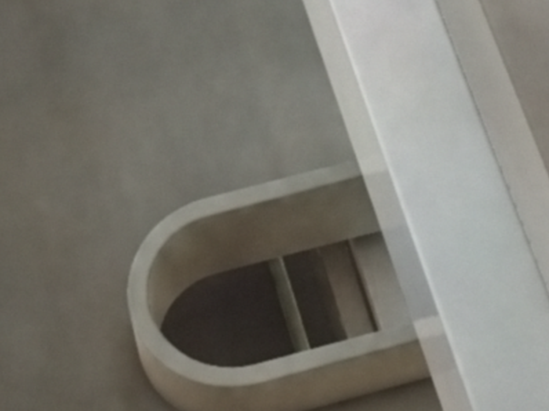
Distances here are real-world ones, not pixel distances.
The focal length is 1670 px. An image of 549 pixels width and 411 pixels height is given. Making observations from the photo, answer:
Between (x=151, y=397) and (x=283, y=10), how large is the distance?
0.943 ft

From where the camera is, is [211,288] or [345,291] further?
[211,288]

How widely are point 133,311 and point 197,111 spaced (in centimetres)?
18.6

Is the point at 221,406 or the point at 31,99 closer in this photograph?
the point at 221,406

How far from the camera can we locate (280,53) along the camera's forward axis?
1.12 metres

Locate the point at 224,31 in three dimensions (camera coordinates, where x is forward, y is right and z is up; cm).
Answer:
(112.4, -3.4, 11.7)

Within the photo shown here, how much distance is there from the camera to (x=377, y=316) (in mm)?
1074

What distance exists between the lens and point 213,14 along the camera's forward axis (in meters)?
1.13

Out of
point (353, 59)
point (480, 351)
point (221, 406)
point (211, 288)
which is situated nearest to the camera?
point (480, 351)

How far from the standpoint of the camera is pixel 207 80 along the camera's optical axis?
1107 millimetres

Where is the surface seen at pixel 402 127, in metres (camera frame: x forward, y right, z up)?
(0.791, 0.060, 0.037)

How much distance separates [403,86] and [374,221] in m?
0.27

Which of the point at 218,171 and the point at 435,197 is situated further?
the point at 218,171

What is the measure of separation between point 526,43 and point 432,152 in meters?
0.19

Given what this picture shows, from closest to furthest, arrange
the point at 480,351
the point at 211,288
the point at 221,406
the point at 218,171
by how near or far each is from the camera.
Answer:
the point at 480,351
the point at 221,406
the point at 218,171
the point at 211,288

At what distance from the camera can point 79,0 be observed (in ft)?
3.72

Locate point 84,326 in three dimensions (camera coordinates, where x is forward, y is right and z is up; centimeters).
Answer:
(103.1, -11.7, -7.4)

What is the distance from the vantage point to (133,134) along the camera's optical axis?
108.9 cm

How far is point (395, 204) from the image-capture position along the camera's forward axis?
31.03 inches

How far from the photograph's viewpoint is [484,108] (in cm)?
81.5

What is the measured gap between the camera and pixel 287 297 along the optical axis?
3.702 feet

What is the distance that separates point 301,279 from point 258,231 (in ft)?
0.78

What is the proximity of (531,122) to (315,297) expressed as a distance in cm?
31.3
